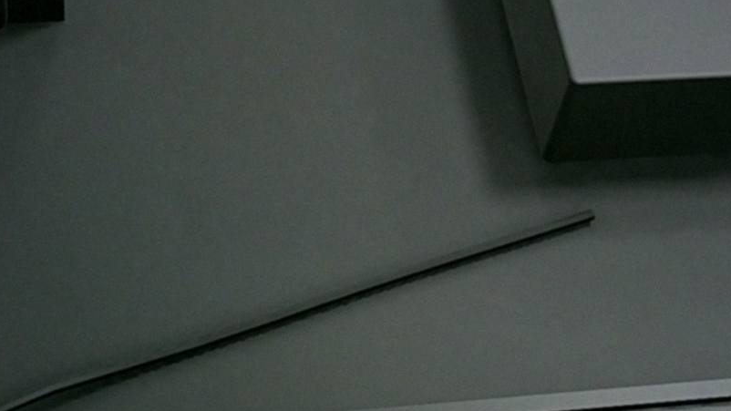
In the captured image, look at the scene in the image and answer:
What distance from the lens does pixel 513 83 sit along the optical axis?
982 mm

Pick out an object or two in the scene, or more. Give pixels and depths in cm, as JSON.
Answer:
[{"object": "long thin strip", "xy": [491, 247], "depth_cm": 91.3}]

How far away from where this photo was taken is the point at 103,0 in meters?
0.98

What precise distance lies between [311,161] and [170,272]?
99 mm

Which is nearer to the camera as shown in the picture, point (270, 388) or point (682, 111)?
point (270, 388)

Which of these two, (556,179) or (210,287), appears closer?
(210,287)

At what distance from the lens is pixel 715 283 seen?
0.93 meters

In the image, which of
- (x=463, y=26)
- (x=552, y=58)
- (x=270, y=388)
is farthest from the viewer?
(x=463, y=26)

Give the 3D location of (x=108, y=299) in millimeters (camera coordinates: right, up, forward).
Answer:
(-124, -45, 876)

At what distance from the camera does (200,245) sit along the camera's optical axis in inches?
35.41

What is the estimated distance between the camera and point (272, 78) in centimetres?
96.3

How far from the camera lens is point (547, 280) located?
0.91m

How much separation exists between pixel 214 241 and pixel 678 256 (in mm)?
237

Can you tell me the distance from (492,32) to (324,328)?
214 mm

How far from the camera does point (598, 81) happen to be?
35.43 inches

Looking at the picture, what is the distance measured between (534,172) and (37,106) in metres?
0.26

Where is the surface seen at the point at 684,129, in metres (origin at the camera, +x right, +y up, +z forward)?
(0.166, 0.039, 0.947)

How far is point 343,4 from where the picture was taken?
3.272ft
